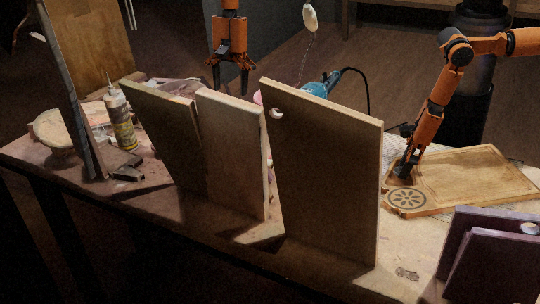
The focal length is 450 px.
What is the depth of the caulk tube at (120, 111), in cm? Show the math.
Physical span ~ 6.0 cm
Endpoints: (108, 115), (128, 109)
Apparent span = sqrt((128 - 108)**2 + (115 - 109)**2) = 21 px
Distance = focal length * physical span / apparent span = 450 * 6.0 / 21 = 128.6 cm
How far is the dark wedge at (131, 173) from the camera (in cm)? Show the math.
Physical span ~ 8.3 cm
Endpoints: (115, 171), (144, 175)
Apparent span = sqrt((144 - 115)**2 + (175 - 171)**2) = 29 px
Distance = focal length * physical span / apparent span = 450 * 8.3 / 29 = 128.8 cm
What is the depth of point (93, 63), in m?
1.72
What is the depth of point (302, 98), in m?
0.74
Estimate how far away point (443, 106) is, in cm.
102.6
